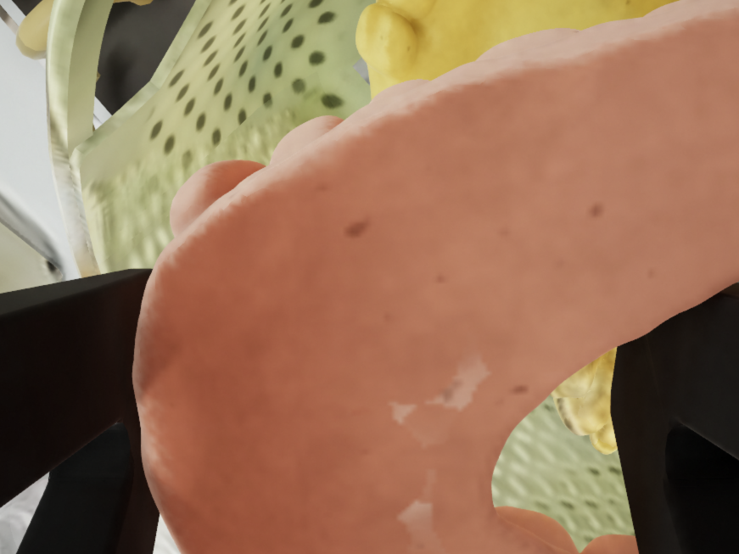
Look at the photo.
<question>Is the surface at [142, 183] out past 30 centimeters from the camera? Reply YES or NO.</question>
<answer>NO</answer>
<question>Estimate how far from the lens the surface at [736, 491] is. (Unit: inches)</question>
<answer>2.5 inches</answer>
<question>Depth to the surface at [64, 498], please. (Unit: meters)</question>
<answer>0.065 meters</answer>
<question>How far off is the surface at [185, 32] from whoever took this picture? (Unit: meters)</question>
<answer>0.126 meters</answer>
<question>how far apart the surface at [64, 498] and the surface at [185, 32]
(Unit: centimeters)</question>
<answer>7.9 centimeters</answer>
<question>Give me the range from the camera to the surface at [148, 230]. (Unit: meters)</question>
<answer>0.145 meters</answer>
